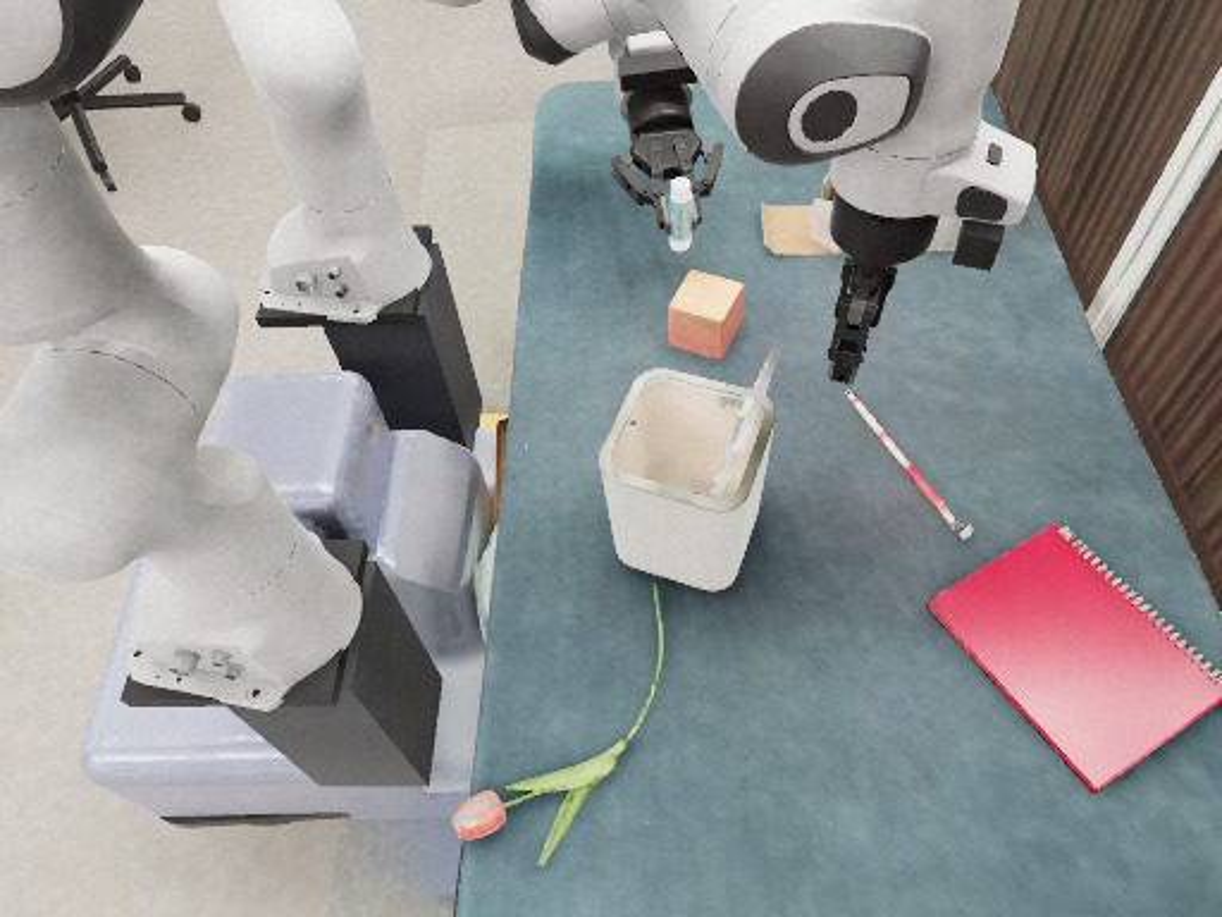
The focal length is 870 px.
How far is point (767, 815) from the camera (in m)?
0.737
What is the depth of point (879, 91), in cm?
47.7
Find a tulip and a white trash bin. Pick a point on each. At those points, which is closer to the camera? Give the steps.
Tulip: at (492, 817), depth ≈ 72.1 cm
White trash bin: at (705, 440), depth ≈ 88.5 cm
Comparison: 72.1 < 88.5
Closer to the camera: tulip
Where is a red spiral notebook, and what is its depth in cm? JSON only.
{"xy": [1134, 669], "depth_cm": 78.1}
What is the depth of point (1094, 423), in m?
0.955
